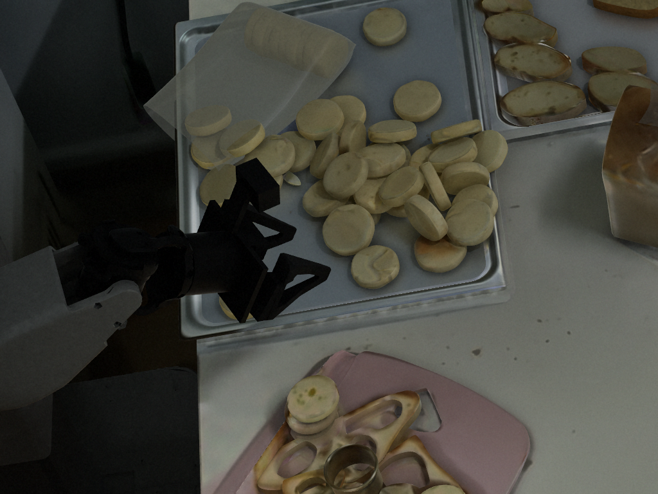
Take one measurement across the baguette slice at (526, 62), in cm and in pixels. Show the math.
Real span ≈ 8.5 cm
Opposite edges: (494, 62), (571, 62)
Span in pixels = 571 - 494 = 77 px
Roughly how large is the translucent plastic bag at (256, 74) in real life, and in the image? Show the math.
Real span ≈ 19.2 cm
Opposite edges: (192, 143), (306, 21)
Span in pixels = √((306 - 192)² + (143 - 21)²) = 167 px
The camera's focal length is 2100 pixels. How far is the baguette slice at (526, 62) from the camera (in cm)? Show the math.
Distance from the camera = focal length × real span / span in pixels = 2100 × 8.5 / 77 = 231.8 cm
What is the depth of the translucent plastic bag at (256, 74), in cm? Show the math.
Distance from the camera = focal length × real span / span in pixels = 2100 × 19.2 / 167 = 241.4 cm
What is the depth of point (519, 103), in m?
2.278
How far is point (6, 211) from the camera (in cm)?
301.9
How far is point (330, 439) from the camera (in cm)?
206.4
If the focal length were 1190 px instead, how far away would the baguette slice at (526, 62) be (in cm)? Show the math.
Distance from the camera = focal length × real span / span in pixels = 1190 × 8.5 / 77 = 131.4 cm
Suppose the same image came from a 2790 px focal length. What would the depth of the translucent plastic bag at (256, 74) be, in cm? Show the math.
Distance from the camera = focal length × real span / span in pixels = 2790 × 19.2 / 167 = 320.8 cm
